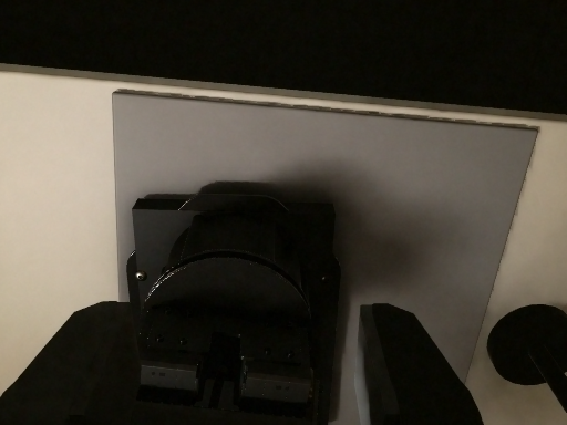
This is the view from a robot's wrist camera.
Q1. Figure out the depth difference between the point at (34, 55) and the closer point at (245, 221)
In millimetres, please. Return JSON.
A1. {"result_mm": 410}

Q2. Please identify which of the point at (461, 420) and the point at (124, 204) is nearest the camera. Return JSON.
A2. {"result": "point at (461, 420)"}

Q3. If I'm looking through this camera, how far away is the point at (524, 182), in millimetres? Return JSON.
A3. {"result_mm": 387}

Q4. How far does the point at (500, 153) lie from the point of view of this shot, in millimetres? Return JSON.
A4. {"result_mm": 371}

Q5. Compute the depth of the point at (93, 170) in camera coordinates. In millimetres, please. Return JSON.
A5. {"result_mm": 380}

Q6. Please estimate how far the point at (461, 420) lies from the point at (124, 204). In millimetres, please. Return JSON.
A6. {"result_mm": 325}

